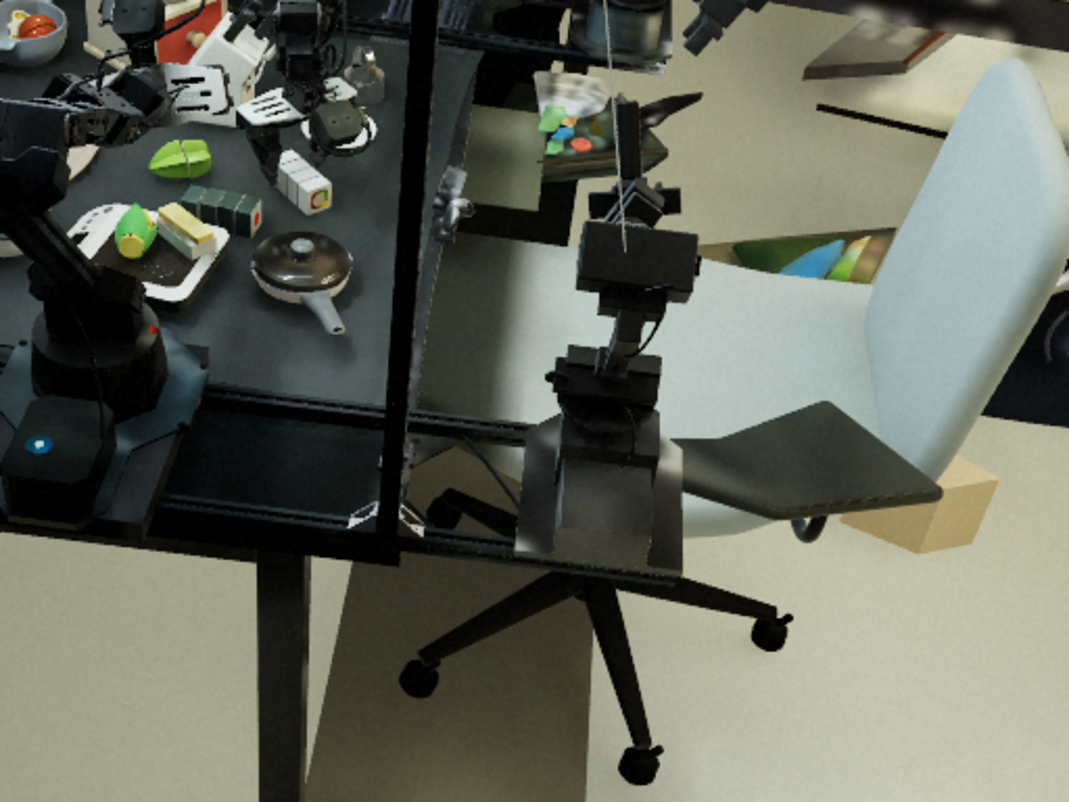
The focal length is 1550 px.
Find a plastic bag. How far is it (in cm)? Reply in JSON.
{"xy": [571, 88], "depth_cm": 246.3}
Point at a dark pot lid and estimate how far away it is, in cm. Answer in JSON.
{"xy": [280, 266], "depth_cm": 179.1}
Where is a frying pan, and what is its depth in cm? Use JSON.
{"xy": [326, 314], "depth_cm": 174.1}
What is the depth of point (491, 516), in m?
2.500
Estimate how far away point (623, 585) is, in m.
2.396
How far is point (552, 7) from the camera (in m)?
2.499
